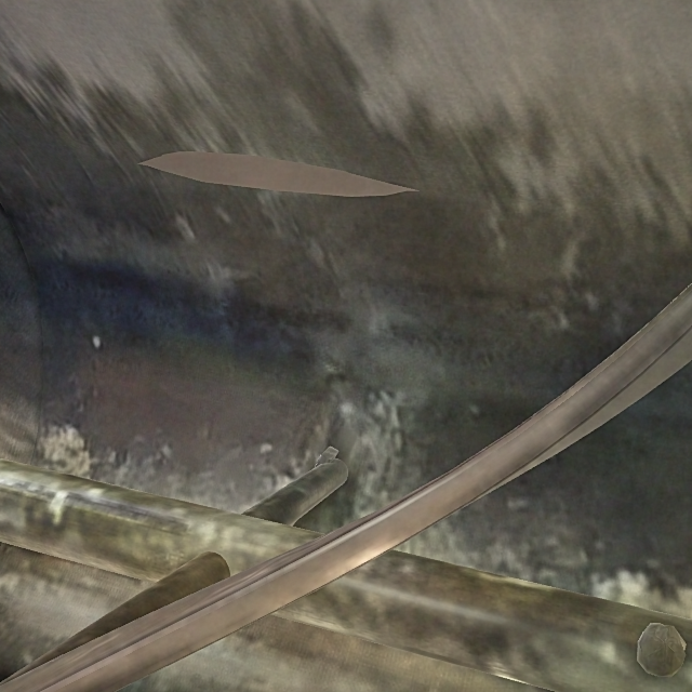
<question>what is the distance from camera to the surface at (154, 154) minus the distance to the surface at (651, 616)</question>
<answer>Around 13.4 cm deeper.</answer>
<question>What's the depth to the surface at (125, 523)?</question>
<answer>Approximately 28.4 cm.</answer>
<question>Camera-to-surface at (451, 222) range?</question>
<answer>Close to 36.1 cm.</answer>
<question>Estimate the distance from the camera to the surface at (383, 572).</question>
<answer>Close to 25.9 cm.</answer>
